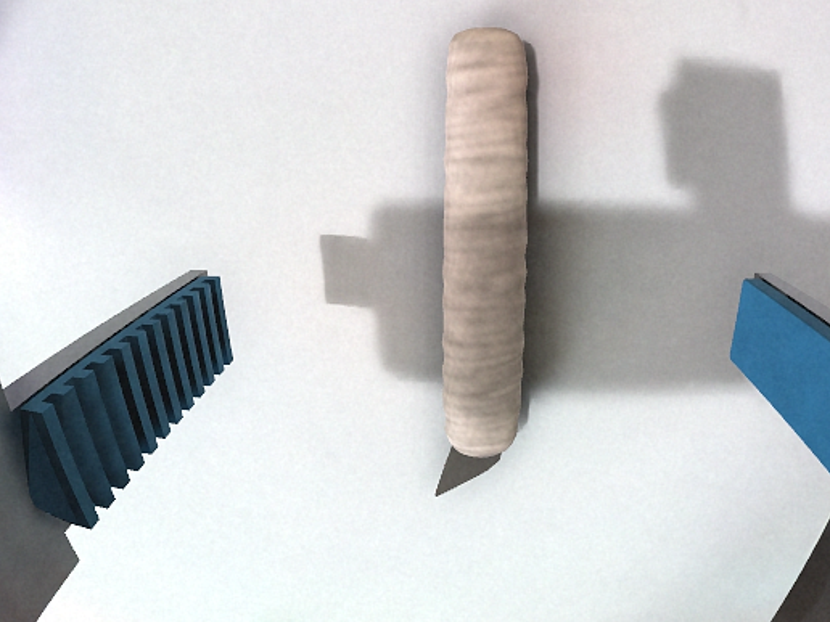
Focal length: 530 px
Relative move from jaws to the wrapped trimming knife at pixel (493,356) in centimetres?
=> 0.3 centimeters right / 1.8 centimeters down / 2.4 centimeters forward
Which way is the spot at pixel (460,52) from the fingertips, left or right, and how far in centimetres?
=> 0.4 centimeters left
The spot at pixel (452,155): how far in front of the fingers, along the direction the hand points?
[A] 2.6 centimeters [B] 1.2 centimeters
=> [A]
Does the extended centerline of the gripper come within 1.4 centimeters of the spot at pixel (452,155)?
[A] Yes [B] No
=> [B]
